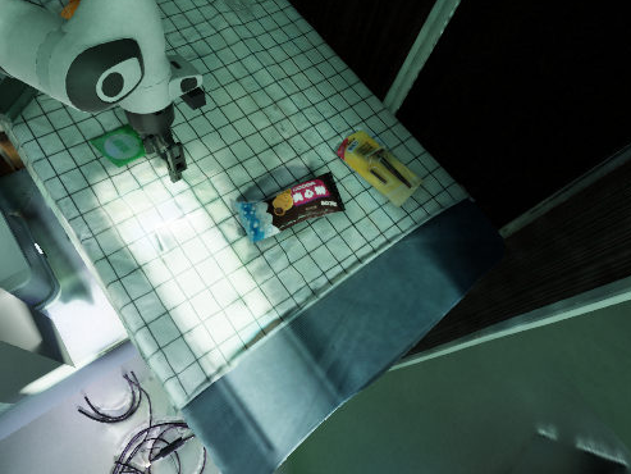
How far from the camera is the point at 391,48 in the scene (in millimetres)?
1010

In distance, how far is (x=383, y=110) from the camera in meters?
0.98

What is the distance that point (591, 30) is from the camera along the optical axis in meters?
0.77

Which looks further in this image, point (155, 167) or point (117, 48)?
point (155, 167)

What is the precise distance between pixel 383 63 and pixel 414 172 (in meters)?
0.33

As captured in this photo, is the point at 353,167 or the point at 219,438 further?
the point at 353,167

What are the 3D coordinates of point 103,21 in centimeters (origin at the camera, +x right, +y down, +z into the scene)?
(-24.9, -25.3, 47.6)

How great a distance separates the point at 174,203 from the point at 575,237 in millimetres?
803

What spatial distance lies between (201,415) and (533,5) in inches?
36.23

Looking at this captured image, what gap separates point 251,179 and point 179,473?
943mm

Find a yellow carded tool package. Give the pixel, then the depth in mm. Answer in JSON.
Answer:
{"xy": [383, 162], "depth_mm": 903}

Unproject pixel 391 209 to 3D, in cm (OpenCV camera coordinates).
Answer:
(15.8, -5.9, 88.3)

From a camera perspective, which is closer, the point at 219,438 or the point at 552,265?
the point at 219,438

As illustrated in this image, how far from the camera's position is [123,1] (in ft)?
1.57

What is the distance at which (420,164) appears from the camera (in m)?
0.94

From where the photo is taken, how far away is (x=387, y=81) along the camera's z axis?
108.2 cm

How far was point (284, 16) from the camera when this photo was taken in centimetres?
104.7

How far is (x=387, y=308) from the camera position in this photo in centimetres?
79.9
